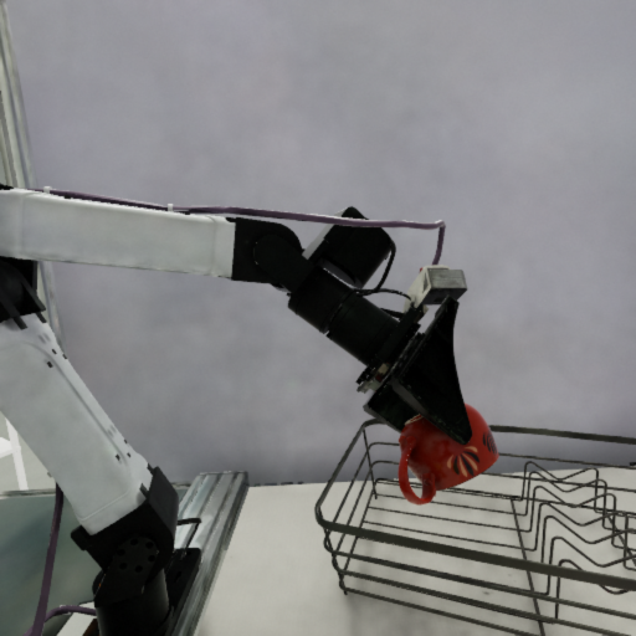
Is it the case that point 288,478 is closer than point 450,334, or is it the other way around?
point 450,334

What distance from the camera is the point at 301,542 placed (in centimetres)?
49.7

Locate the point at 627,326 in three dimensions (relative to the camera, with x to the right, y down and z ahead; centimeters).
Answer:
(51.6, 1.3, 60.9)

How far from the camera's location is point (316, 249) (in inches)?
14.18

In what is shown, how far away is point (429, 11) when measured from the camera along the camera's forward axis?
0.55m

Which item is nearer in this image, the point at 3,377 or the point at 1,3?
the point at 3,377

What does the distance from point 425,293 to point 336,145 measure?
341mm

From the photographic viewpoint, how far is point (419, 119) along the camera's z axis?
572mm

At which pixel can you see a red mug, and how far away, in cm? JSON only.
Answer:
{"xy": [429, 455], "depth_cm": 31.2}

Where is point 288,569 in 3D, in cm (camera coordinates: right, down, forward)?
(-3.6, 31.2, 45.3)

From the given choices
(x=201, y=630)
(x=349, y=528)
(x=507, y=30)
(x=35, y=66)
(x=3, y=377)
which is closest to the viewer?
(x=3, y=377)

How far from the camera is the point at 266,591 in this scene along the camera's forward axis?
1.390 feet

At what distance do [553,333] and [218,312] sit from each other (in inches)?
22.54

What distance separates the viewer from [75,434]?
31.7cm

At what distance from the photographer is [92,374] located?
2.177ft

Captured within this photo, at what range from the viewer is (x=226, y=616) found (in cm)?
39.7

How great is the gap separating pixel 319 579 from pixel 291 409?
0.27 meters

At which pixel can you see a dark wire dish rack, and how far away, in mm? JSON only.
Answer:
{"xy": [481, 558], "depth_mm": 311}

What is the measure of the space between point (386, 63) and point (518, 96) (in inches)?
8.15
